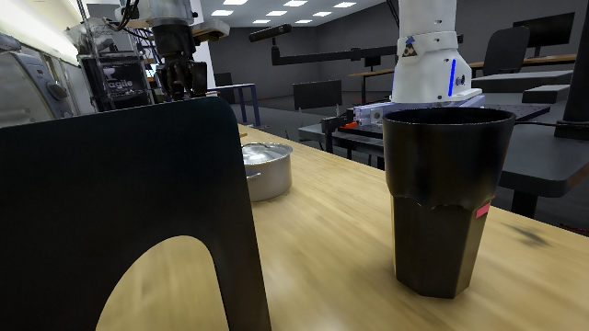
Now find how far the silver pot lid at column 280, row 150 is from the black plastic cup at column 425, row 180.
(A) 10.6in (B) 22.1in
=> A
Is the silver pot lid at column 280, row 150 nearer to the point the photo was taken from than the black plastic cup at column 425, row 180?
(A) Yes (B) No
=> B
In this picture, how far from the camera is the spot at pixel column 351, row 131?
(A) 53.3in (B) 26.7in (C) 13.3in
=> B
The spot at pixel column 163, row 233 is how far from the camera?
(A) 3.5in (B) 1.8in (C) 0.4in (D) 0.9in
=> A
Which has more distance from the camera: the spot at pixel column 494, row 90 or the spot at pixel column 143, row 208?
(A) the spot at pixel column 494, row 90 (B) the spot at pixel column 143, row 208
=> A
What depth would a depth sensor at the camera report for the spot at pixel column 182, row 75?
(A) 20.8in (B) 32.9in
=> A
